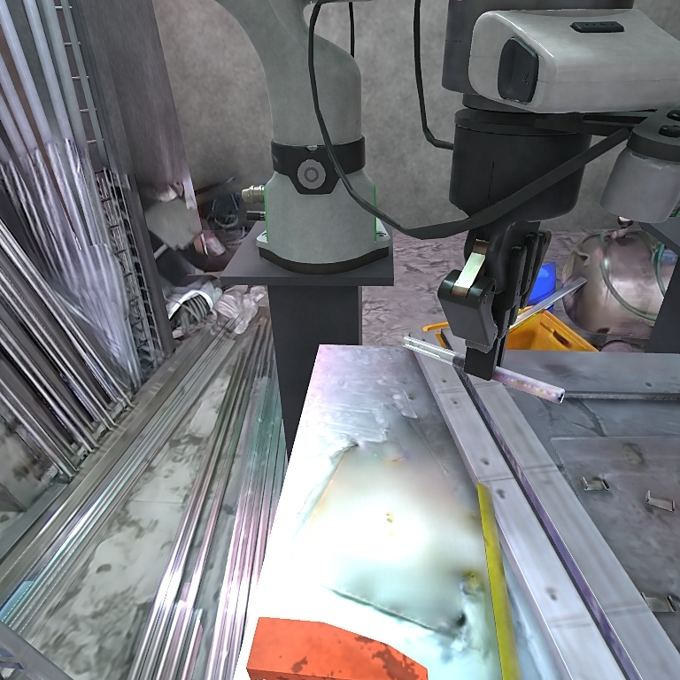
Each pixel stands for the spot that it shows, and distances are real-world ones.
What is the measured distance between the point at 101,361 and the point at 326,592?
5.173 ft

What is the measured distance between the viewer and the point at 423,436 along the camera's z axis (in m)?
0.394

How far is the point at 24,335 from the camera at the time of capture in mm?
1441

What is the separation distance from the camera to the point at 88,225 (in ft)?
5.226

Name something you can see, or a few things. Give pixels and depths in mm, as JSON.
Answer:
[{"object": "long yellow strip", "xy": [497, 564], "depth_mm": 288}, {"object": "metal profile", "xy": [652, 642], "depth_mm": 249}, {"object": "thin metal rod", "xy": [668, 396], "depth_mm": 418}]

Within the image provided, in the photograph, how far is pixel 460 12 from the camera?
0.240 m

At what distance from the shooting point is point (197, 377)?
6.272 ft

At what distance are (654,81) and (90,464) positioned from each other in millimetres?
1638

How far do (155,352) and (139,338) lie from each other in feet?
0.278

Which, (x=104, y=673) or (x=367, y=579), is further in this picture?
(x=104, y=673)

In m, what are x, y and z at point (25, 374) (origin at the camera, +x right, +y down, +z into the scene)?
(-0.892, 0.097, 1.408)

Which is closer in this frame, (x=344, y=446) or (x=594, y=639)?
(x=594, y=639)

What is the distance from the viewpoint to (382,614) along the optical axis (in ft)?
0.904

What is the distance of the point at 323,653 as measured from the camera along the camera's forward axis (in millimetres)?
240

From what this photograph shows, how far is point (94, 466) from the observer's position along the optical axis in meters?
1.489

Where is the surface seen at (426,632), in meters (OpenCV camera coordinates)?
(0.046, 0.157, 0.267)

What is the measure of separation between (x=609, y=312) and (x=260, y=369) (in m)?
1.294

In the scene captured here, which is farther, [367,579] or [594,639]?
[367,579]
